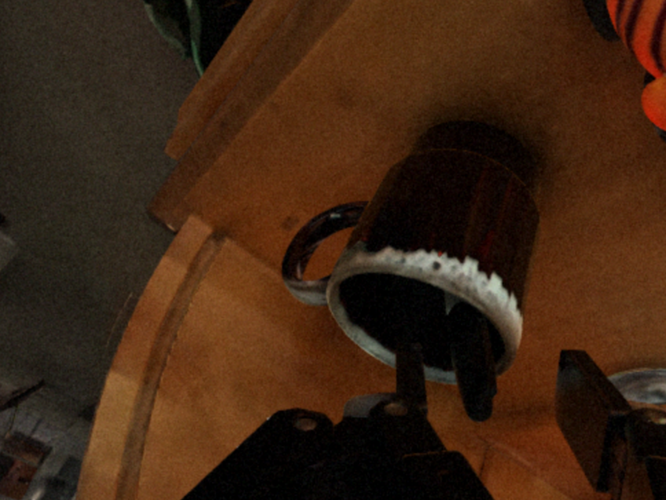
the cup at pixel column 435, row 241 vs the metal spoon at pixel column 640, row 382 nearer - the cup
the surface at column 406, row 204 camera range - 0.206 m
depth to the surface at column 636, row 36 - 0.134 m
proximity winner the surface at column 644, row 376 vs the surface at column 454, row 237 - the surface at column 454, row 237
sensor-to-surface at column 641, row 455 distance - 0.102 m
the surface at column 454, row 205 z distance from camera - 0.202 m
